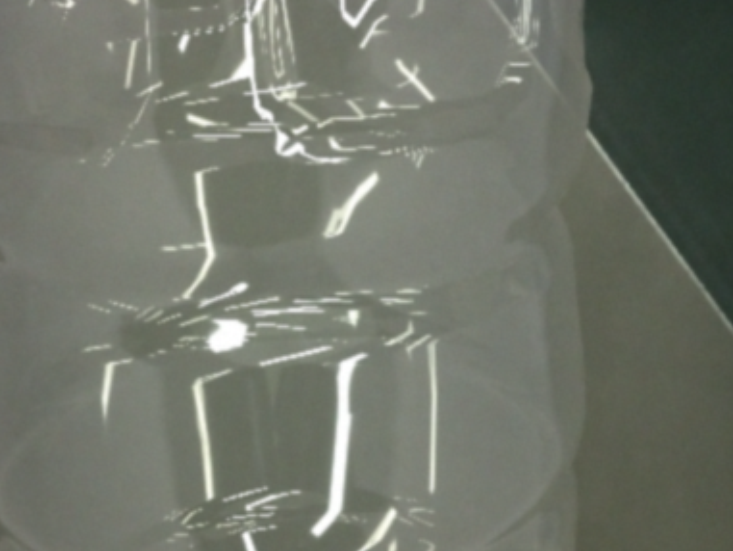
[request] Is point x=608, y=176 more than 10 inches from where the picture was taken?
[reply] no
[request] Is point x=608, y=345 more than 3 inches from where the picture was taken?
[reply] yes
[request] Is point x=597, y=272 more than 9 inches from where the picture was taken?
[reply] no
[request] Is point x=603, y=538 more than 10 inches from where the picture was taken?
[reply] no
